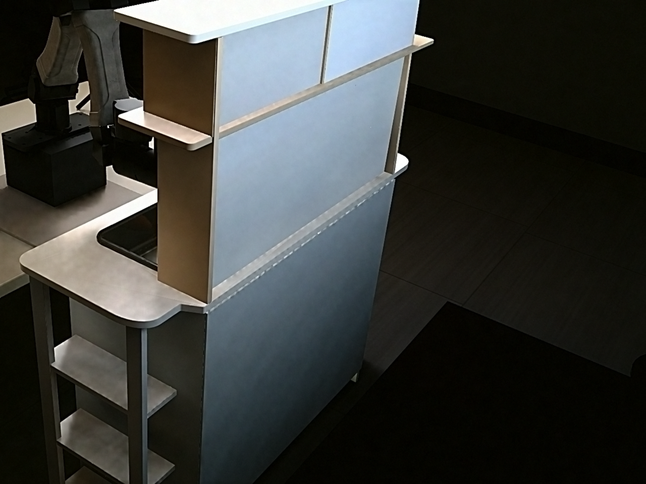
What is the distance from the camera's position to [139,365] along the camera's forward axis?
110.1 cm

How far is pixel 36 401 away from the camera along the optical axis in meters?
1.663

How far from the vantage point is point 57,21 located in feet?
4.192

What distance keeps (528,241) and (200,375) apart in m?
1.642

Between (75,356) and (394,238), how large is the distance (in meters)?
1.380

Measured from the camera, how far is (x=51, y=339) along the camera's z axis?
1.211 m

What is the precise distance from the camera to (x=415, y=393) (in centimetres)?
181.7

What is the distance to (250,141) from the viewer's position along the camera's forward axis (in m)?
1.084

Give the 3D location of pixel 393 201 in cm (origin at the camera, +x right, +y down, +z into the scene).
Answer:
(24.9, -14.3, 268.7)

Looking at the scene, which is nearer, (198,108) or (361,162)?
(198,108)

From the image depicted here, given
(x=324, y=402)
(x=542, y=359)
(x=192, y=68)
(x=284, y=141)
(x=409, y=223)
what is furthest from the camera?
(x=409, y=223)

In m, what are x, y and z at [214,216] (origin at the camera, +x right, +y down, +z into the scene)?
(-0.146, -0.035, 1.033)

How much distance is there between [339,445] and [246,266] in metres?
0.618

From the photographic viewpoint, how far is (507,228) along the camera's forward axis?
2608 millimetres

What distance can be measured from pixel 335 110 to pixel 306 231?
212 millimetres

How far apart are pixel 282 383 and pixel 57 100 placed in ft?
2.310

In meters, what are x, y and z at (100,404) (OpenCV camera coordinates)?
(-0.392, 0.287, 1.348)

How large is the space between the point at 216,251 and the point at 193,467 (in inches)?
15.76

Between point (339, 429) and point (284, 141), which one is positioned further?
point (339, 429)

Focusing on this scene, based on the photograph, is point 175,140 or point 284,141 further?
point 284,141

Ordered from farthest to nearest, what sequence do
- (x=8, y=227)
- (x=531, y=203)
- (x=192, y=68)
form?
(x=531, y=203)
(x=8, y=227)
(x=192, y=68)

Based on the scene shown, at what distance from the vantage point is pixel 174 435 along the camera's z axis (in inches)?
49.80

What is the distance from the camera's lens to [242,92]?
3.318 feet
